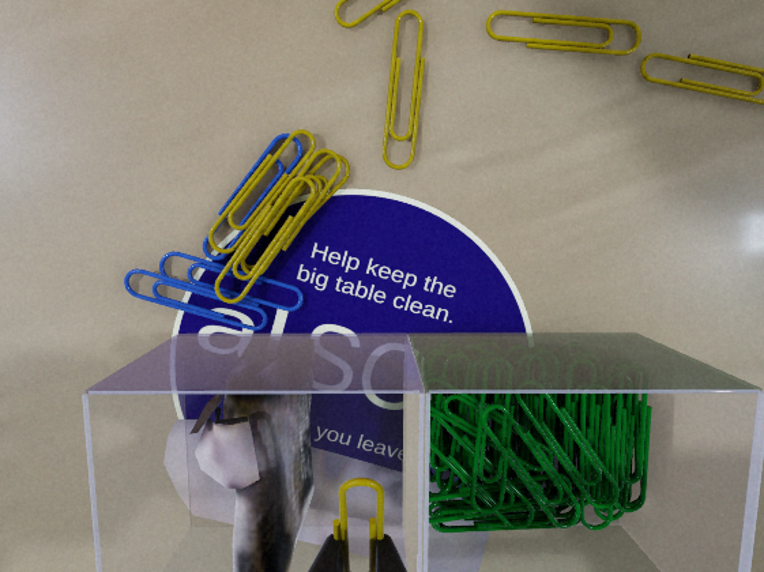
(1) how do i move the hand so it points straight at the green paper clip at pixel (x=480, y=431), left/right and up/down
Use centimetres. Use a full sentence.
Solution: The in-plane displacement between the gripper axis and the green paper clip at pixel (x=480, y=431) amounts to 3.7 centimeters right and 0.6 centimeters up.
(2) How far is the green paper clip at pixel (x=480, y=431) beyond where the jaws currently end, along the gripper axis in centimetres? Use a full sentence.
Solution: Depth-wise, along the approach, the green paper clip at pixel (x=480, y=431) lies in front of the fingers by 4.1 centimeters.
